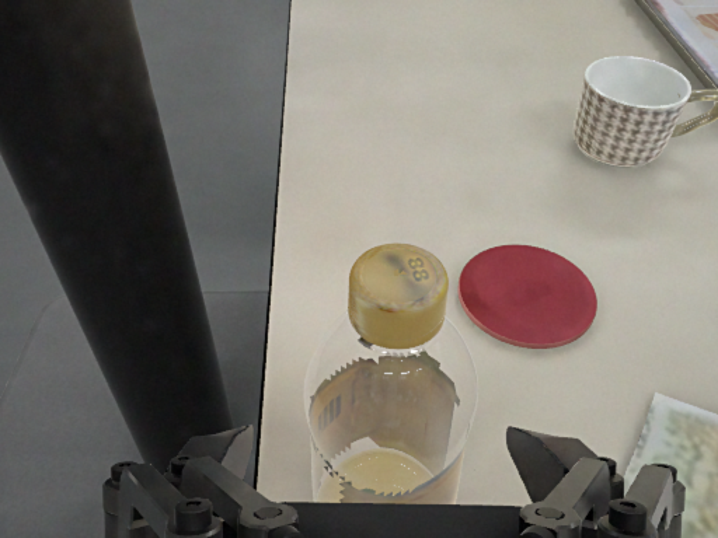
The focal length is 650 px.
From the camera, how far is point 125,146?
20.00 inches

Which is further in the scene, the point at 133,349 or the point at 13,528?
the point at 13,528

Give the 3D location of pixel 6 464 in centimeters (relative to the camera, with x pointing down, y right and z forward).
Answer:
(26.2, -47.2, 86.3)

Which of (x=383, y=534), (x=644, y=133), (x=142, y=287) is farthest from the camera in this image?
(x=142, y=287)

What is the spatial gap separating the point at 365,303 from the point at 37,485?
83.0cm

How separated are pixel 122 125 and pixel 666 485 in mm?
464

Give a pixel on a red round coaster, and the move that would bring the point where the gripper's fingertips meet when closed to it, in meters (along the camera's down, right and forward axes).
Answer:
[494, 286], offset (-0.046, 0.082, 0.194)

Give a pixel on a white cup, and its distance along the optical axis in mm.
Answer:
(613, 125), 493 mm

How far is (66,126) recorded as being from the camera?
1.545ft

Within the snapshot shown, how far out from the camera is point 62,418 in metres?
0.913

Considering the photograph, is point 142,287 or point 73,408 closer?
point 142,287

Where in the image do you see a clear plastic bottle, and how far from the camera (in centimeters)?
[386,429], 19.9 centimeters

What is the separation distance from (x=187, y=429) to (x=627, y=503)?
72.5 centimetres

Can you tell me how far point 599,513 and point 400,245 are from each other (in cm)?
9.1

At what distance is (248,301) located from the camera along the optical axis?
42.17 inches

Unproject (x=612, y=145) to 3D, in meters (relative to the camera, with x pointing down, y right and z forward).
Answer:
(-0.097, 0.198, 0.504)

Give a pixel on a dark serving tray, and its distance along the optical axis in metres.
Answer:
(679, 44), 0.637 metres

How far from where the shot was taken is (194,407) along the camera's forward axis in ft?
2.490

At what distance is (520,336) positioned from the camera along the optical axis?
0.395m

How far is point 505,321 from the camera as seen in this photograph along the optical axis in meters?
0.403

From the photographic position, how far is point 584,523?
0.141 m
